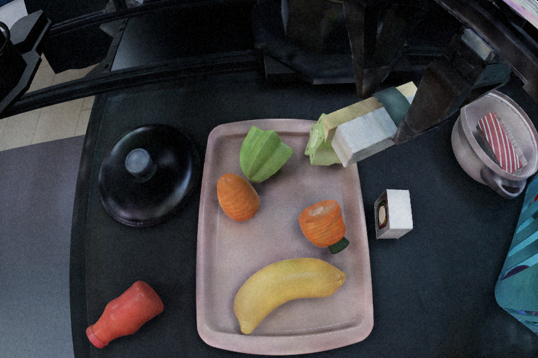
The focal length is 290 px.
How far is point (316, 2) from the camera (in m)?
0.276
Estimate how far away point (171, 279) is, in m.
0.231
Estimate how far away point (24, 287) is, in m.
0.772
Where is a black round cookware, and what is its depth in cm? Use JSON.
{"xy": [159, 170], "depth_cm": 26.4}
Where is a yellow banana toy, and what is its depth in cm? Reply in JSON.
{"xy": [254, 307], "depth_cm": 19.9}
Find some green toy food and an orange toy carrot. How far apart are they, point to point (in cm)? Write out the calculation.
Green toy food: pixel (258, 152), depth: about 24.9 cm
Orange toy carrot: pixel (315, 222), depth: about 23.3 cm
Offset across the image: about 7.5 cm
Depth offset = 24.9 - 23.3 = 1.6 cm
Distance = sqrt(offset across the image^2 + depth offset^2) = sqrt(7.5^2 + 1.6^2) = 7.7 cm
